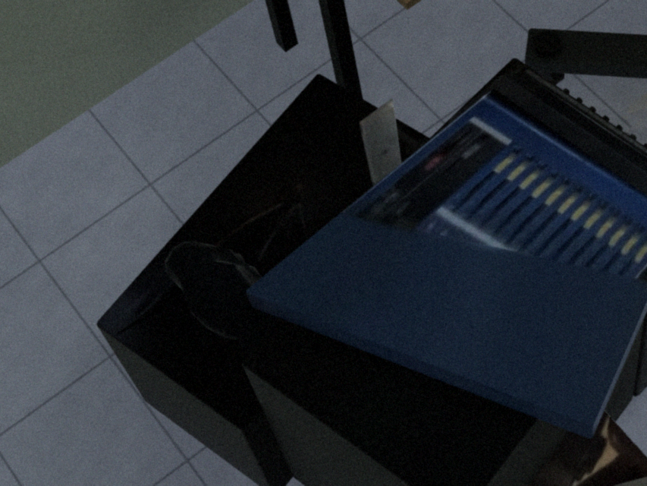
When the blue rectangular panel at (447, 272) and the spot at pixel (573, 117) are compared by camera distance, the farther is the spot at pixel (573, 117).
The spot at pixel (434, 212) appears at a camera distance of 2.32 m.
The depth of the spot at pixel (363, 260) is 2.30 m.
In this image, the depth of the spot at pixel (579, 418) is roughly 2.13 m.
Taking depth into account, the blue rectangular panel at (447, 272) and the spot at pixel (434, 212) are 0.11 m apart.
